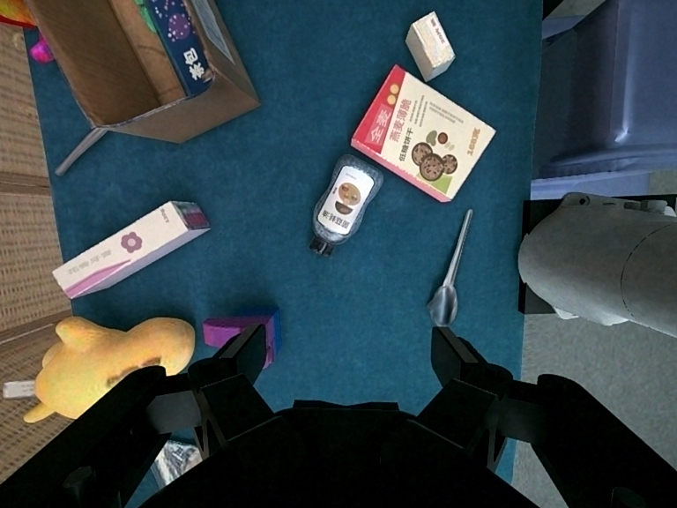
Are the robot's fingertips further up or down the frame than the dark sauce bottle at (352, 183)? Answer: Down
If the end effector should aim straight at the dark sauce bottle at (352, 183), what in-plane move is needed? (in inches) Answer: right: 0.1, then up: 4.2
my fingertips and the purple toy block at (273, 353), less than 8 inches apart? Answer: No
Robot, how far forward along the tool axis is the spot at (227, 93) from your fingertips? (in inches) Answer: 7.9
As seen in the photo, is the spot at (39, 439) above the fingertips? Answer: No
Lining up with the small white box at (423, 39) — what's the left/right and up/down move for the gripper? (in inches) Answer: right: 3.6, then up: 11.2
